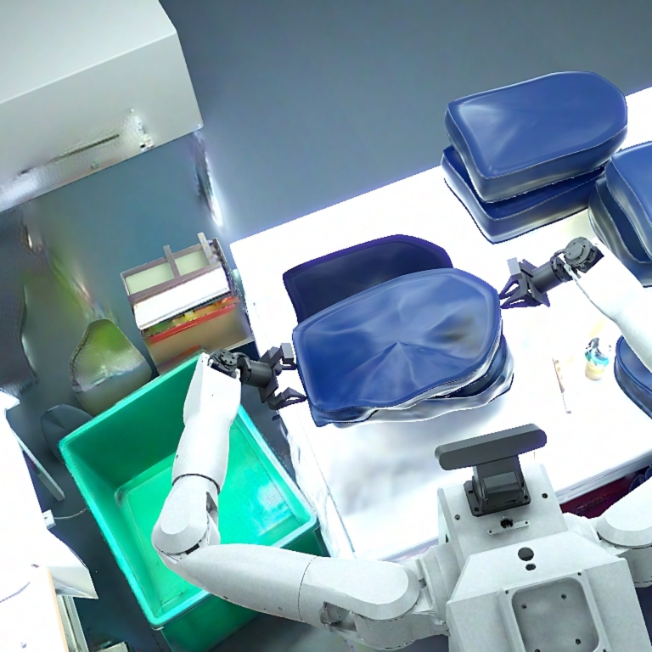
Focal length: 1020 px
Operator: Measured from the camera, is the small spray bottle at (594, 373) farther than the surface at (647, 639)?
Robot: Yes
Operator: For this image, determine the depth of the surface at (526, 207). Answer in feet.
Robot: 9.3ft
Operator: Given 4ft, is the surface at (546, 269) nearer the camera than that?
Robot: No
